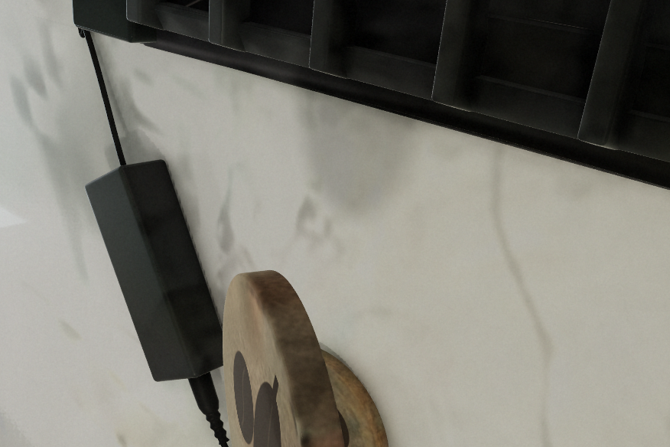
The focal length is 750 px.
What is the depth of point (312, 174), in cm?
36.4
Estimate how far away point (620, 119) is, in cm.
23.8
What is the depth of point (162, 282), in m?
0.422
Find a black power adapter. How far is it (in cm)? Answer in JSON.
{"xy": [141, 265], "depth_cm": 42.8}
